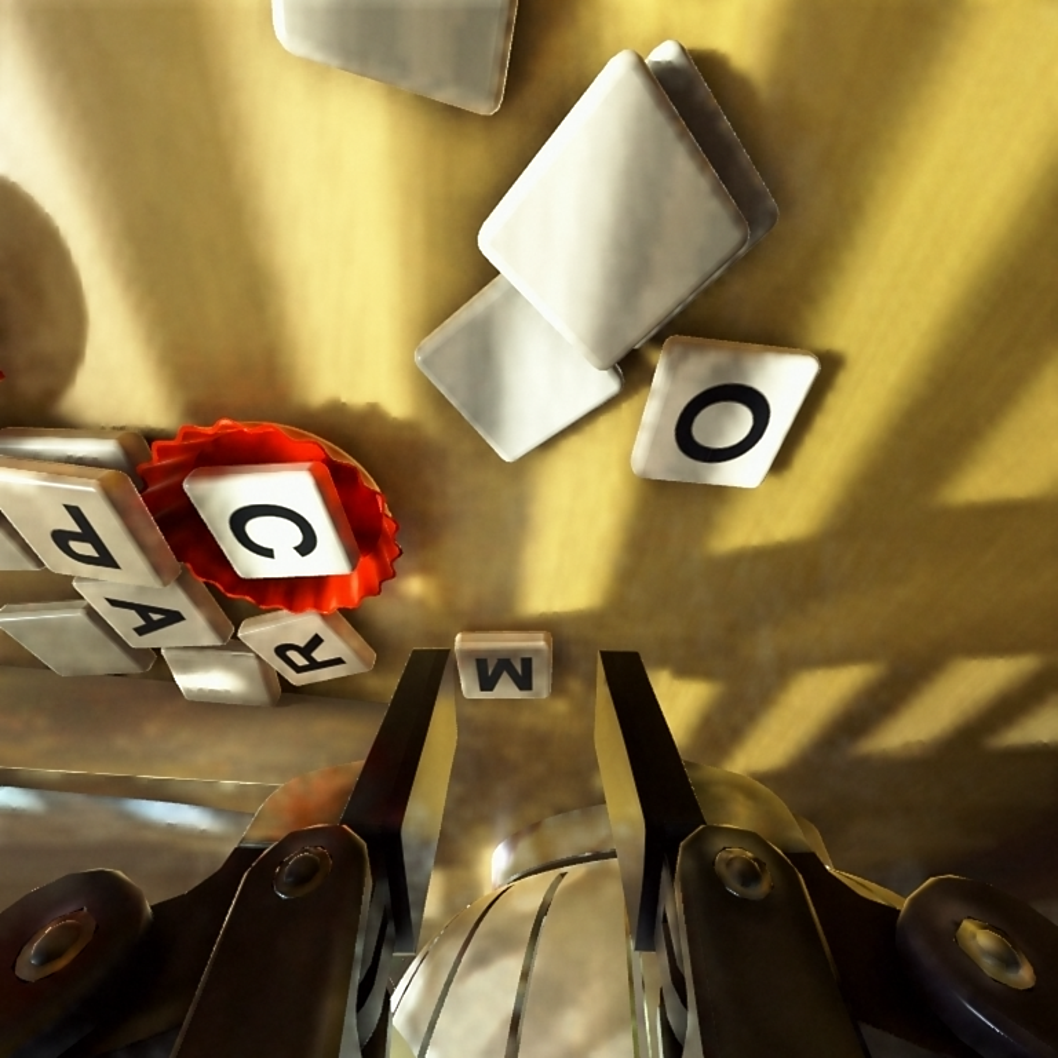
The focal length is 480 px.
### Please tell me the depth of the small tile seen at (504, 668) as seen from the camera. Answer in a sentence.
The small tile seen at (504, 668) sits about 9.6 centimeters away.

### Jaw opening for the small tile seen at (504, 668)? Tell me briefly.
Around 1.9 centimeters across.

